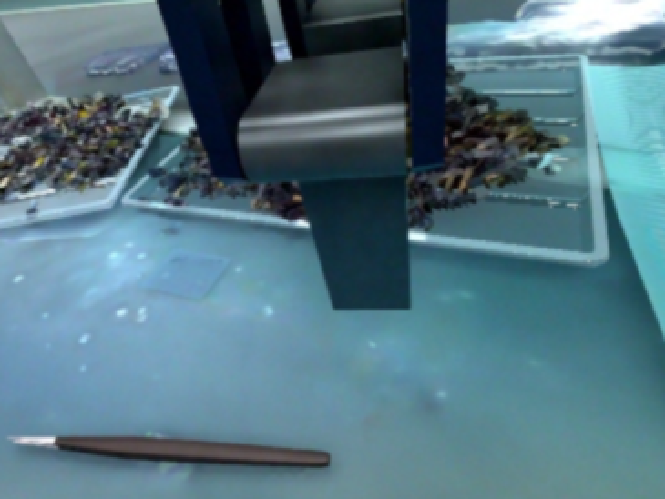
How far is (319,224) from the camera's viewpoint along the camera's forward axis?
0.291 feet

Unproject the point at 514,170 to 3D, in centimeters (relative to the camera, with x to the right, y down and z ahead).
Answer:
(11.0, -4.8, 24.0)

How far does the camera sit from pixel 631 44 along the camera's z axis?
363 millimetres

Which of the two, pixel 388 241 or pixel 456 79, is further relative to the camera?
pixel 456 79

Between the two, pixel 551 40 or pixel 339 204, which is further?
pixel 551 40

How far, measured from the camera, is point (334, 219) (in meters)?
0.087

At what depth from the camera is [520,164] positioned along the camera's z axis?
9.20 inches

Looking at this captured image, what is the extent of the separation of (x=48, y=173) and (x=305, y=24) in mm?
361

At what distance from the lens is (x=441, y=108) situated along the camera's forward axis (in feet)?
0.152

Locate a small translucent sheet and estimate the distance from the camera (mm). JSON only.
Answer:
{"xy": [188, 283], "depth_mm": 234}

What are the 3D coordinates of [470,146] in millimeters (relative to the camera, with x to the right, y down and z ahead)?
(96, -72, 276)

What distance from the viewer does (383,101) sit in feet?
0.169

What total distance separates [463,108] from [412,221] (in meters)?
0.132

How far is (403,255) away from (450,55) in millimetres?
399

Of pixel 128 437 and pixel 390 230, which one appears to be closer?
pixel 390 230

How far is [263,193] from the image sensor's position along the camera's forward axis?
281mm

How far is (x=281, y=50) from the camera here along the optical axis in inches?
20.30
